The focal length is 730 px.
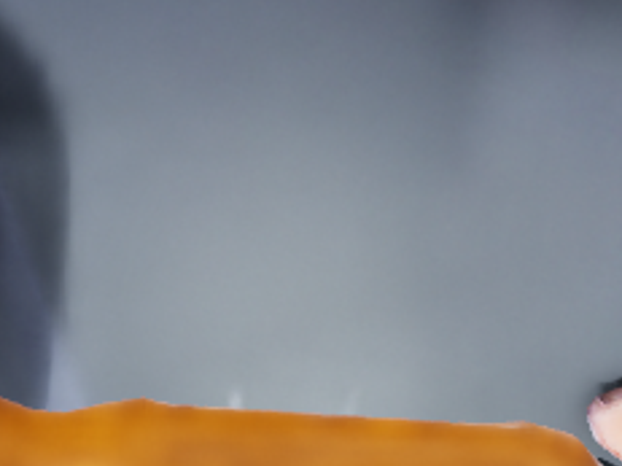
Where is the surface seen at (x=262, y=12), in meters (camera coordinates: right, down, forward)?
(-0.010, -0.044, 0.142)

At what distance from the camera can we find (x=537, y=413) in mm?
179

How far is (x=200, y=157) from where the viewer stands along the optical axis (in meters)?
0.150

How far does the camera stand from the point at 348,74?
14.8cm

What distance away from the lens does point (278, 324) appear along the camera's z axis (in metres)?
0.164

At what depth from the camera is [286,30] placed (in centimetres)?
14.3

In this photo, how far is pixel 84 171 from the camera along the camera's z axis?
14.8cm

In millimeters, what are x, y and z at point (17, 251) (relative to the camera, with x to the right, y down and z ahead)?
(-62, 4, 151)

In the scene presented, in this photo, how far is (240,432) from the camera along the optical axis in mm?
83

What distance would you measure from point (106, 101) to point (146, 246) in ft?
0.105

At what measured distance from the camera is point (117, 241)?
0.503 ft

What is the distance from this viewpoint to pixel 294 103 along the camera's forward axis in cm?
14.8

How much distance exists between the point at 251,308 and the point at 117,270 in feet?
0.099

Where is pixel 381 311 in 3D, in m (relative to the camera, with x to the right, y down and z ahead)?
(0.015, 0.016, 0.166)
